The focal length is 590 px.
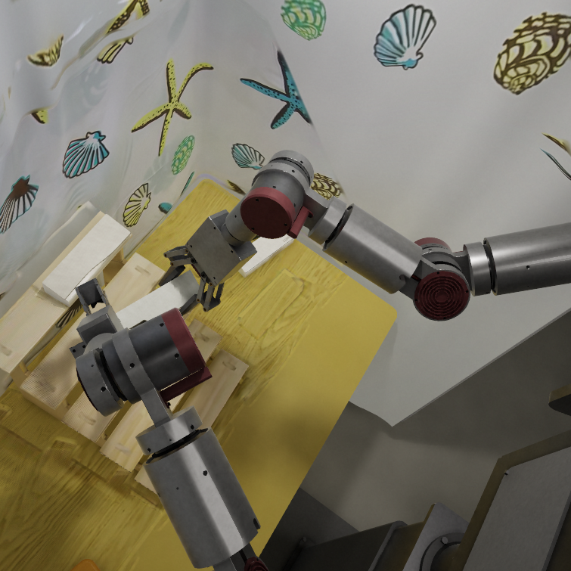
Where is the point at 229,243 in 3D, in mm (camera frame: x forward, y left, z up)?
(863, 81, 62)

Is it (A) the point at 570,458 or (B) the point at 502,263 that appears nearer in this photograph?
(A) the point at 570,458

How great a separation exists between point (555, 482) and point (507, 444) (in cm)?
158.1

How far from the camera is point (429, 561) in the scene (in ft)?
2.976

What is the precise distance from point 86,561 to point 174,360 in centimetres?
65.3

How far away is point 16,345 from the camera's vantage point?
899 mm

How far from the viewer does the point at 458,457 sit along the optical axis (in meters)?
2.058

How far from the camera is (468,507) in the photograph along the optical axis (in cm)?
198.4

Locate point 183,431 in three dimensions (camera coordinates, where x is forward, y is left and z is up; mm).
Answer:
(545, 94, -134)

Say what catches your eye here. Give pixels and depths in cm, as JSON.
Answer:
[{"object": "white rectangular box", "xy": [107, 244], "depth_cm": 97.7}]

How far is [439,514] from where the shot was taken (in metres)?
0.953

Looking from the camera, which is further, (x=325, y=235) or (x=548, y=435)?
(x=548, y=435)

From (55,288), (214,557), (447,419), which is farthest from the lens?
(447,419)

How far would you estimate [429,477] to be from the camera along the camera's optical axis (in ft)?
6.574

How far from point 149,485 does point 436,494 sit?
122.8 cm

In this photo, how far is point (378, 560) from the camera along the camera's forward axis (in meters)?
1.084

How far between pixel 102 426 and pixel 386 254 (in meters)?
0.567

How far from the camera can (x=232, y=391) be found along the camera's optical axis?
1182 millimetres
